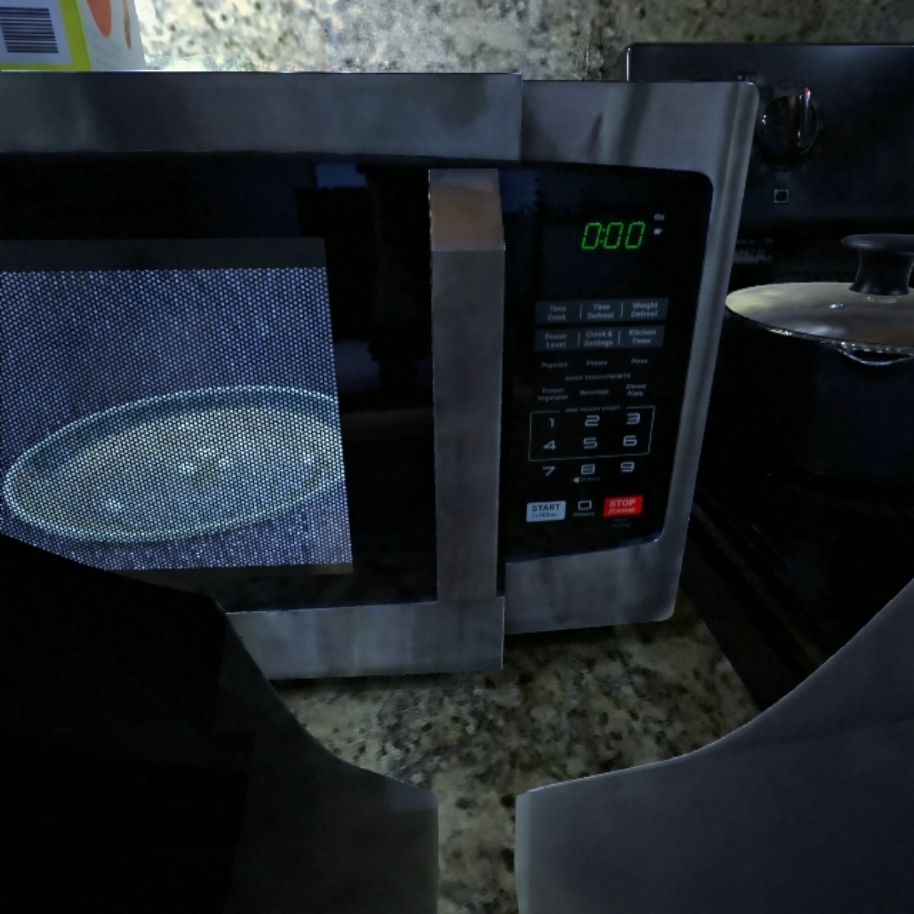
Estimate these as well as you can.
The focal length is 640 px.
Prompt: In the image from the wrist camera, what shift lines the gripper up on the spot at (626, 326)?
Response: right: 7.2 cm, up: 5.8 cm

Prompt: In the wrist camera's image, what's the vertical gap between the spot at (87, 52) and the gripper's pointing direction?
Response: up: 17.2 cm

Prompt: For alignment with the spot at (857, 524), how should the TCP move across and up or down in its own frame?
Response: right: 24.3 cm, down: 6.4 cm

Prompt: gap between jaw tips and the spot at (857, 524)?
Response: 39.4 cm

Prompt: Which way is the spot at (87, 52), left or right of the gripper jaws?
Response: left

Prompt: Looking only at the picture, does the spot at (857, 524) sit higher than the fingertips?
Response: yes

